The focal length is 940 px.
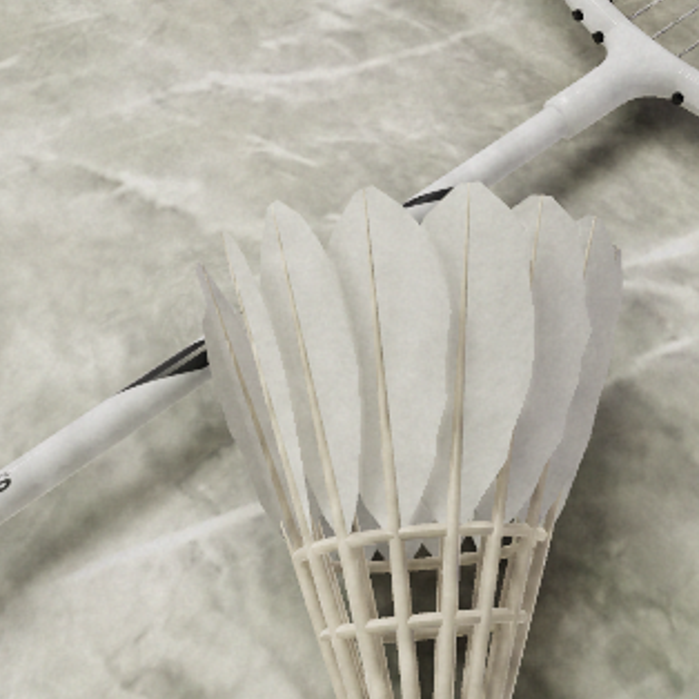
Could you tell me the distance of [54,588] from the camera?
172 millimetres

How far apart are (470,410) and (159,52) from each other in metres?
0.149

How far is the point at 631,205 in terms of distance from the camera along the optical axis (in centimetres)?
18.6

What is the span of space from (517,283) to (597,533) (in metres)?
0.055

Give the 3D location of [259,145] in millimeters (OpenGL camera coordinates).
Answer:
(-19, 46, -212)

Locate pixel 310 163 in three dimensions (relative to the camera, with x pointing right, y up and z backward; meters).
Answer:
(-0.008, 0.041, -0.207)

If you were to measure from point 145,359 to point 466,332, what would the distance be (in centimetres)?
8.4

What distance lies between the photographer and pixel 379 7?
229 millimetres

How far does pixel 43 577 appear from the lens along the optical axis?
17.3 centimetres

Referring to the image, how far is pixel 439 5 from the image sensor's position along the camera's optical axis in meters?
0.226

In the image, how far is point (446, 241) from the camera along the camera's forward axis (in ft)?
0.407

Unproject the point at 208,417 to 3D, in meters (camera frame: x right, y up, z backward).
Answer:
(-0.023, -0.010, -0.181)

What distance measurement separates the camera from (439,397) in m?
0.122

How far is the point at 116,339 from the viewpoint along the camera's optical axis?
193 mm

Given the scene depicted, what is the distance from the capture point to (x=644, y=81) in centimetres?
18.4
